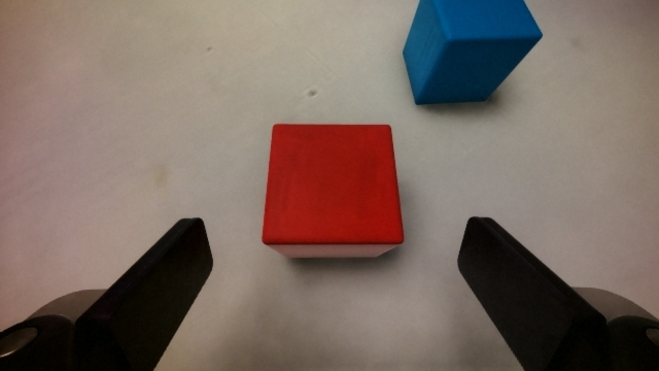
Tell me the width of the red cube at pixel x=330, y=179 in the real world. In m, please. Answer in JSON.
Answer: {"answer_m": 0.049}
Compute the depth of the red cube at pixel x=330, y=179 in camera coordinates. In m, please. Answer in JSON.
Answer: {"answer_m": 0.092}
